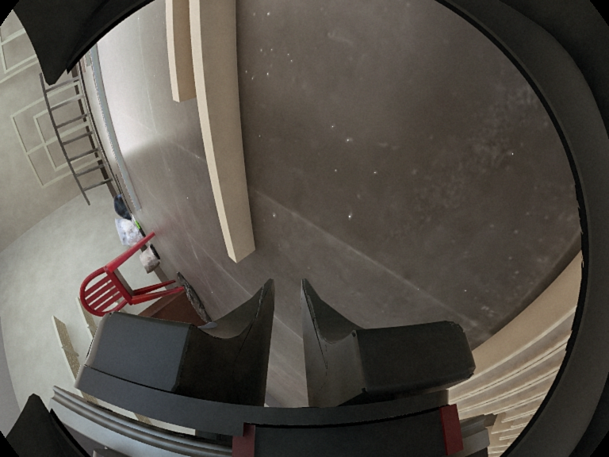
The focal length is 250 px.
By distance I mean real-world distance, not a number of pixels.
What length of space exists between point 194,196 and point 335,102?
372 millimetres

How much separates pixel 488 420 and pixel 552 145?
34.1 cm

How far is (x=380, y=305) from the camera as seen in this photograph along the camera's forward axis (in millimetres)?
239

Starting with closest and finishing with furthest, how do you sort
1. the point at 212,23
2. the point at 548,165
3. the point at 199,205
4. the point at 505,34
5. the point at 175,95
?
the point at 505,34, the point at 548,165, the point at 212,23, the point at 175,95, the point at 199,205

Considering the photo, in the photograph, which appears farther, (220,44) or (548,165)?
(220,44)

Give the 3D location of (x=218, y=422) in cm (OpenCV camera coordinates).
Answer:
(-1.1, 2.4, 2.3)

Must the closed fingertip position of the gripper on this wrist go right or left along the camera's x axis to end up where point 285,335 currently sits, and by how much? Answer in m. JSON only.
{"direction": "left", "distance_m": 0.030}

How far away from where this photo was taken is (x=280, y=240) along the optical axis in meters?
0.305

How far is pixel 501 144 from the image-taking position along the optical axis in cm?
9.9

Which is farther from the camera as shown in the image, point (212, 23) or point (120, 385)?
point (212, 23)

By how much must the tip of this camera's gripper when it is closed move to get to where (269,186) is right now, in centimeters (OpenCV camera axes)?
(-2.7, -7.2, 12.0)

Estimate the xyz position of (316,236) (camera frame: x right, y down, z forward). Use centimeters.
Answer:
(1.2, 0.8, 25.1)

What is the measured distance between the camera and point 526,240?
4.32 inches

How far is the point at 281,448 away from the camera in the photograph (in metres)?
0.023

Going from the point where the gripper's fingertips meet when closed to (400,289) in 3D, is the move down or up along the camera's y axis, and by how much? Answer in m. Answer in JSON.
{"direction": "down", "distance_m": 0.026}

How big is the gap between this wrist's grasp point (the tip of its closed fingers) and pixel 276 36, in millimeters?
176

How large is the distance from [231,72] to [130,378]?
240 millimetres

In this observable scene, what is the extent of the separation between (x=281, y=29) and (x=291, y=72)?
36 millimetres

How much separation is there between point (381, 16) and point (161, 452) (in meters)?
0.185

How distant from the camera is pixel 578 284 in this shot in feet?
0.241

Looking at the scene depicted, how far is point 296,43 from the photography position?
14.8 cm

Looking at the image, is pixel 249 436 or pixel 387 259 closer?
pixel 249 436

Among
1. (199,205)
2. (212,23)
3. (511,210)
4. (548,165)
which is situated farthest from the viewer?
(199,205)

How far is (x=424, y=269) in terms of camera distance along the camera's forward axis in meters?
0.179

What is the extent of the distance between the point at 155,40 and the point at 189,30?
0.178 meters

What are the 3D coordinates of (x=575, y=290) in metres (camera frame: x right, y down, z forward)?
(0.144, 0.033, 0.074)

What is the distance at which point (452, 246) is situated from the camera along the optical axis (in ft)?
0.499
